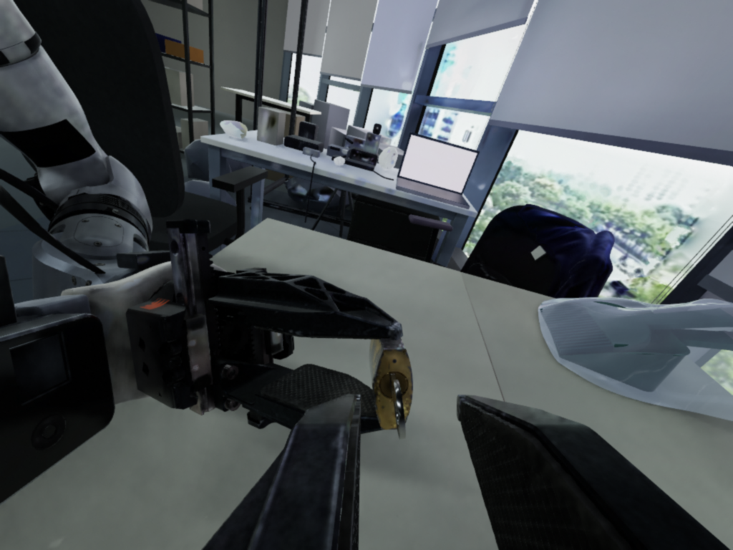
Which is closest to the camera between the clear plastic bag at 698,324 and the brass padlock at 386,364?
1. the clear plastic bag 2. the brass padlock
2
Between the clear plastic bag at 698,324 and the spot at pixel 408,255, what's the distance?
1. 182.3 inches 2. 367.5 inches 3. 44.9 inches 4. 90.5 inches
3
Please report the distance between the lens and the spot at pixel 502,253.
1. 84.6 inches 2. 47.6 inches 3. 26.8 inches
2
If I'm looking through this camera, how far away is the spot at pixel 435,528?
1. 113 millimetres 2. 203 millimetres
2
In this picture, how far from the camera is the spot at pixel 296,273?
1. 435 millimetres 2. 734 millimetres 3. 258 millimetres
1
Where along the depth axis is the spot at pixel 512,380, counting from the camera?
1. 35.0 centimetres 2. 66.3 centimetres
1
